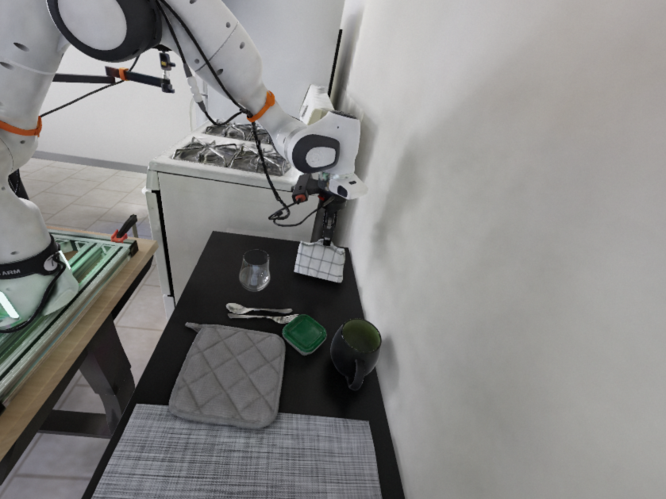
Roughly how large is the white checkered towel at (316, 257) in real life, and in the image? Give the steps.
Physical span ≈ 14.3 cm
Endpoints: (297, 253), (344, 263)
Span in the image = √((344 - 297)² + (263 - 253)²) = 48 px
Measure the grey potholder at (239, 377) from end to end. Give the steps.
Physical span ≈ 20.9 cm
Endpoints: (181, 369), (281, 383)
Span in the image = √((281 - 181)² + (383 - 369)²) = 101 px
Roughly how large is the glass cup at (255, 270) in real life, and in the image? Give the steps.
Physical span ≈ 11.7 cm
Endpoints: (255, 249), (255, 291)
Span in the image = 291 - 249 = 42 px
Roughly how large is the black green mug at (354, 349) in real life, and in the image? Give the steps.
Physical span ≈ 12.4 cm
Endpoints: (339, 372), (373, 324)
Span in the image = √((373 - 339)² + (372 - 324)²) = 59 px
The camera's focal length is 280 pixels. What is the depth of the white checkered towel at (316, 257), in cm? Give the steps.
Distance = focal length · physical span / span in the image = 280 · 14.3 / 48 = 83.4 cm
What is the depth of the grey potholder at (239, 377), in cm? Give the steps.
Distance = focal length · physical span / span in the image = 280 · 20.9 / 101 = 57.9 cm
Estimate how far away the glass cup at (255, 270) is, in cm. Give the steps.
Distance = focal length · physical span / span in the image = 280 · 11.7 / 42 = 78.0 cm
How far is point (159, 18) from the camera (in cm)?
38.5
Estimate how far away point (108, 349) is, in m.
0.765
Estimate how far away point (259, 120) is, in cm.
64.5
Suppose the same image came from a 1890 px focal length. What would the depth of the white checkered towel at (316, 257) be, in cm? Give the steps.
Distance = focal length · physical span / span in the image = 1890 · 14.3 / 48 = 563.1 cm
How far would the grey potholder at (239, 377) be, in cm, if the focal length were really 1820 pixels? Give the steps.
Distance = focal length · physical span / span in the image = 1820 · 20.9 / 101 = 376.6 cm
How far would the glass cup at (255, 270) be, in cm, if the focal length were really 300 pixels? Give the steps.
Distance = focal length · physical span / span in the image = 300 · 11.7 / 42 = 83.6 cm
